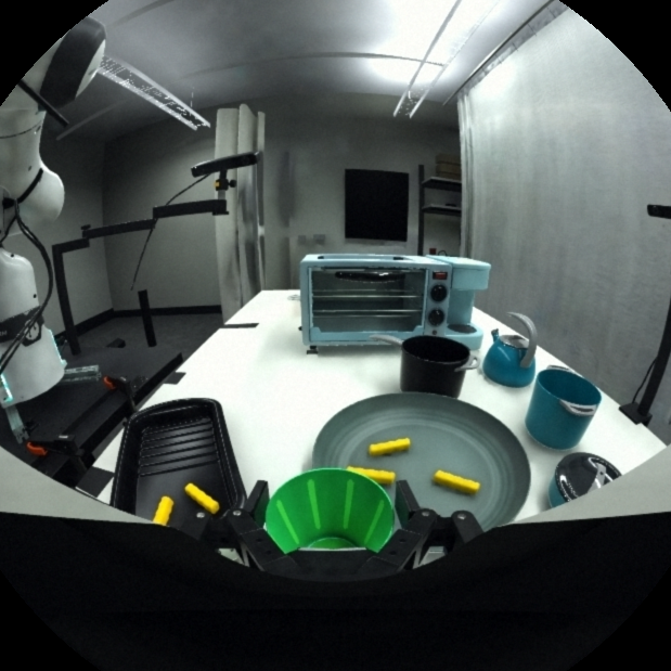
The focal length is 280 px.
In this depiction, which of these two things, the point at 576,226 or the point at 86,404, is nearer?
the point at 86,404

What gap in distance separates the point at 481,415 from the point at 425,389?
0.312ft

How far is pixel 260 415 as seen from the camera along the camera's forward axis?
1.324 ft

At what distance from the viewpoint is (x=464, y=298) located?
2.188 ft

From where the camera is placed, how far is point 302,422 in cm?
39.2

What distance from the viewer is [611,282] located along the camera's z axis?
0.667m

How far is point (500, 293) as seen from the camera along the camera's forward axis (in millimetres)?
1529

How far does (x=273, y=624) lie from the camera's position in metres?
0.010

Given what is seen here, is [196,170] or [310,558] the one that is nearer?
[310,558]

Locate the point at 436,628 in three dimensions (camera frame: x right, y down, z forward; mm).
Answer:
(7, 19, 10)

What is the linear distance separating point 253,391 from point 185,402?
123 millimetres

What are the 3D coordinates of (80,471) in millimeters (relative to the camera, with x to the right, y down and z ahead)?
(-356, 189, 242)

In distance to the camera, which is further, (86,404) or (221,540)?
(86,404)

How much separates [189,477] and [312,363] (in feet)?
1.143

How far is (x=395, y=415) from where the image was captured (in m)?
0.385

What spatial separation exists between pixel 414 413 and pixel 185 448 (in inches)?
12.79

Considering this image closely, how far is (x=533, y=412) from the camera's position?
0.318 meters
